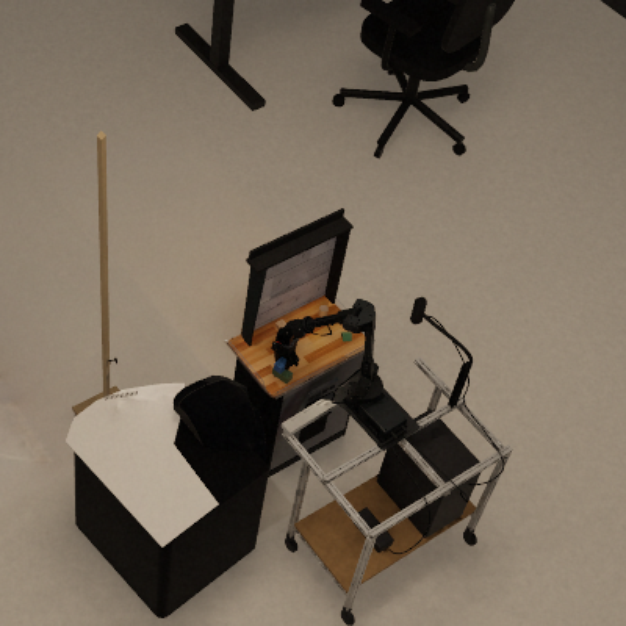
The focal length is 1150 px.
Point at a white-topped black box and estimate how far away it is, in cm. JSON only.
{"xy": [149, 500], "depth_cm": 327.2}
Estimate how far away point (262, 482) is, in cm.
340.2
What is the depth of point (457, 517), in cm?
366.8
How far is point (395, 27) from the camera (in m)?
4.497
